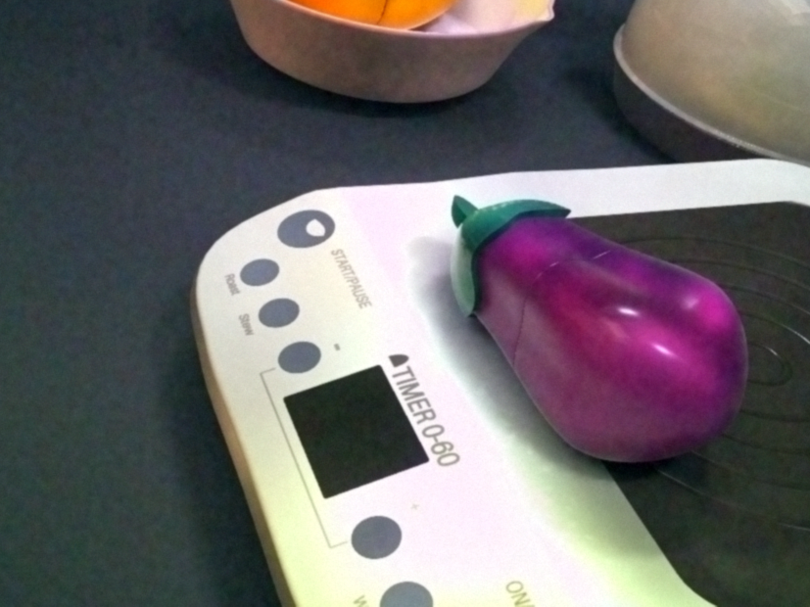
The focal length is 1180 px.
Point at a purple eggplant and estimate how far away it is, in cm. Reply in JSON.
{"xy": [649, 372], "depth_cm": 19.9}
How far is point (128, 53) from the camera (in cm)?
39.8
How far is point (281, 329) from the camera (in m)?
0.247
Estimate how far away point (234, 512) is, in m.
0.240
